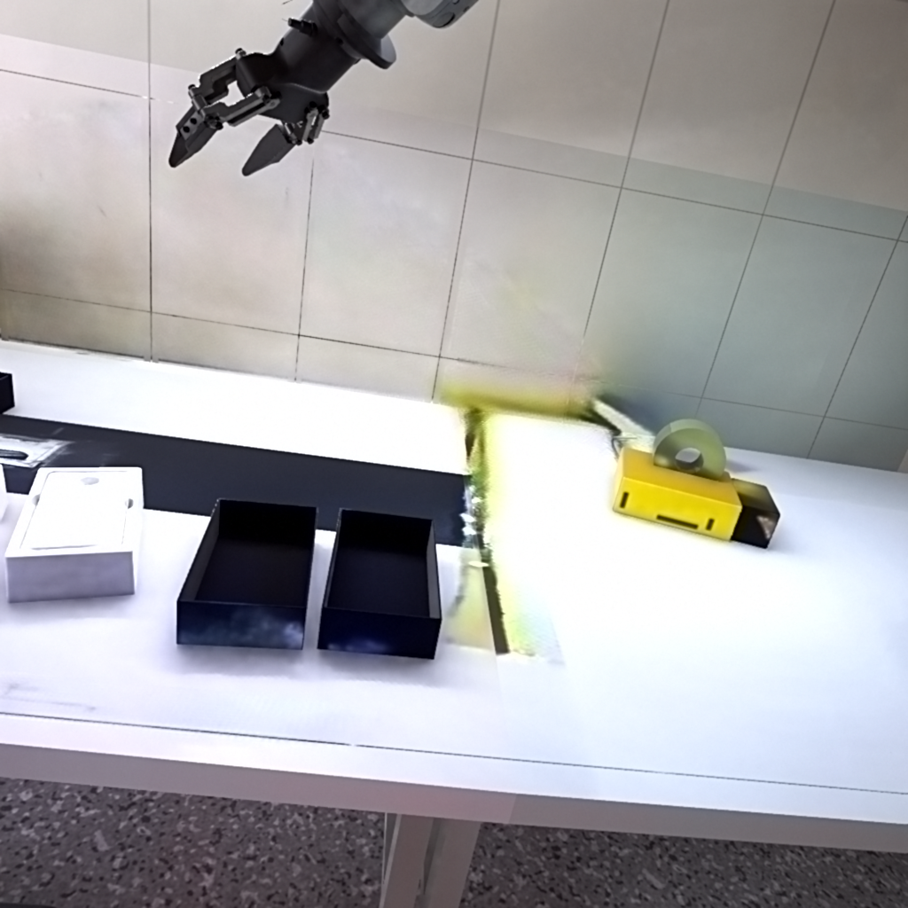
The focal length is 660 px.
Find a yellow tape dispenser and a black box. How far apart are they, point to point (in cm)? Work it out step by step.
Yellow tape dispenser: pixel (750, 513), depth ~ 89.4 cm
Black box: pixel (370, 574), depth ~ 69.1 cm
Offset across the image ~ 49.1 cm
Depth offset = 89.4 - 69.1 = 20.3 cm
Total distance = sqrt(offset across the image**2 + depth offset**2) = sqrt(49.1**2 + 20.3**2) = 53.1 cm
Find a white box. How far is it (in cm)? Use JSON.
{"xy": [65, 580], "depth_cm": 57.3}
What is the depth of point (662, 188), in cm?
110.1
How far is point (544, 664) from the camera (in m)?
0.610
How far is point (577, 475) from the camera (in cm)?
103.6
